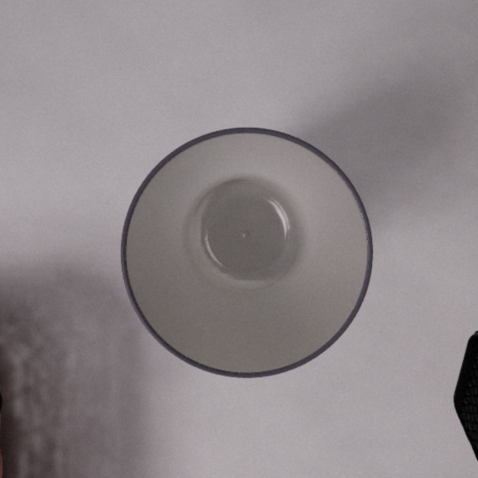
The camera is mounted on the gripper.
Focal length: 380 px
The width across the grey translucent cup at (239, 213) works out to 6.9 centimeters.
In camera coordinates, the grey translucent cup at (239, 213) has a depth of 19.7 centimeters.
